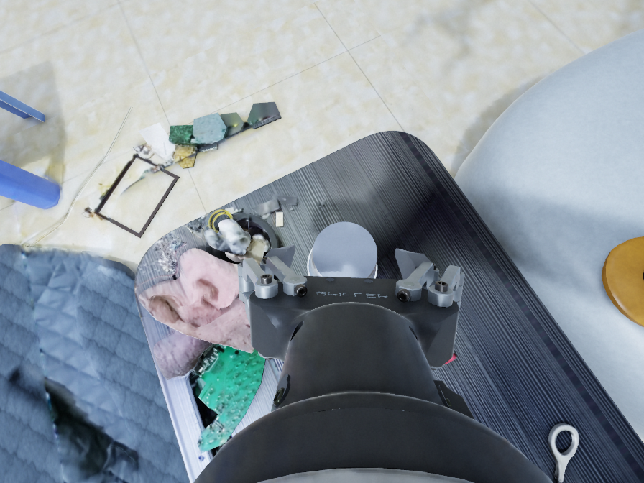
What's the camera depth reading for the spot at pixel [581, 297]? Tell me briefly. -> About 30 centimetres.
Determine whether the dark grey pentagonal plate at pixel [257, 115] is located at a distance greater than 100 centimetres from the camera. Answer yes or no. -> no
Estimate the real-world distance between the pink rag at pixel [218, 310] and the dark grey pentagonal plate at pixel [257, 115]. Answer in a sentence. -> It's about 54 centimetres.
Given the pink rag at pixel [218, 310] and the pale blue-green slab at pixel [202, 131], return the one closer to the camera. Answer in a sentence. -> The pink rag is nearer the lens.
